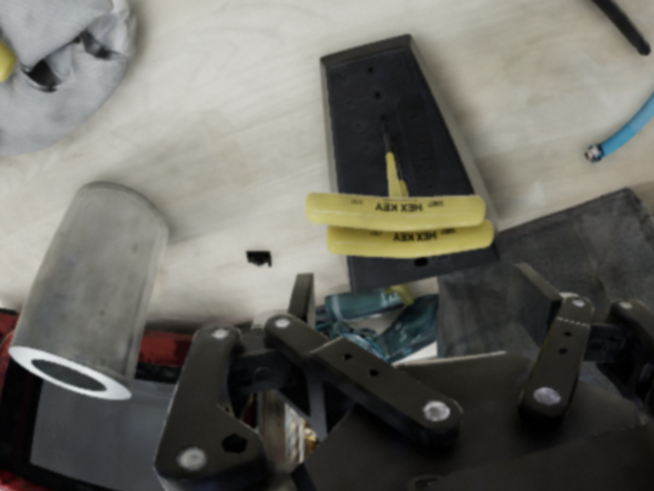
Distance from the jaw tips to the grey cloth @ <69, 20> along the approach axis? In millimeters, please.
24 mm.
Distance from the jaw tips to the silver metal cylinder @ <113, 229> along the approach axis? In millimeters, please.
92 mm.
Distance from the jaw tips to point <44, 283> along the approach axis? In millimeters, please.
36 mm.
Distance from the jaw tips to point <90, 283> along the approach axis? In millimeters, please.
49 mm.
